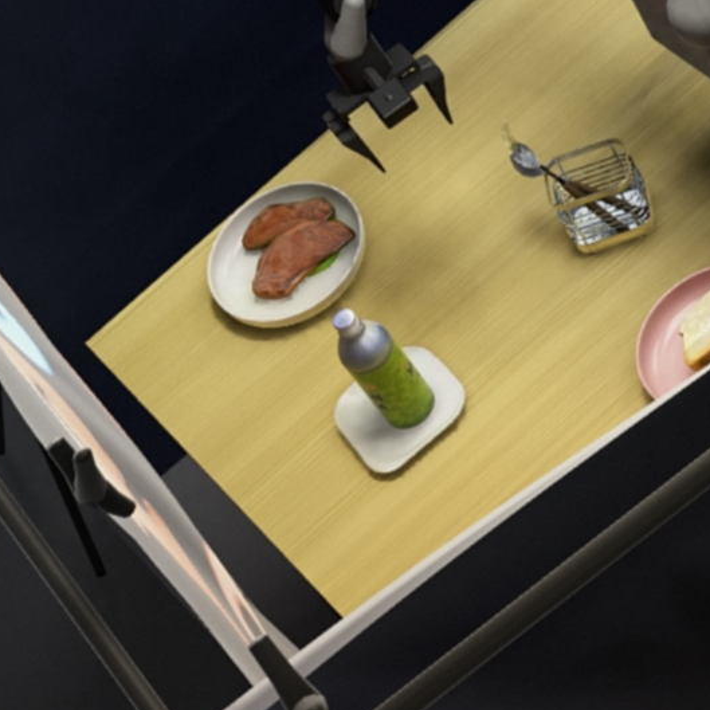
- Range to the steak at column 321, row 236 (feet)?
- 12.9 feet
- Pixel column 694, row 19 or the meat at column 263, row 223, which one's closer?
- pixel column 694, row 19
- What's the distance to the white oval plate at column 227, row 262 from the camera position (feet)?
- 13.0 feet
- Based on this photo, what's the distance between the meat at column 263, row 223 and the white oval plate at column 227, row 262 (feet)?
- 0.2 feet
